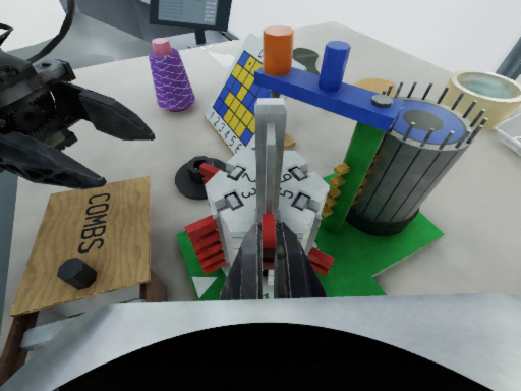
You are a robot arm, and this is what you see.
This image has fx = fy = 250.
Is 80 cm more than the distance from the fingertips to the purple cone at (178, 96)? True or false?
true
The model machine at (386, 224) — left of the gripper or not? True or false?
false
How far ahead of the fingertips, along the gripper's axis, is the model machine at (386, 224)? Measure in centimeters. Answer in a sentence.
The fingertips would draw level with the model machine at (386, 224) after a forward move of 7.9 cm.
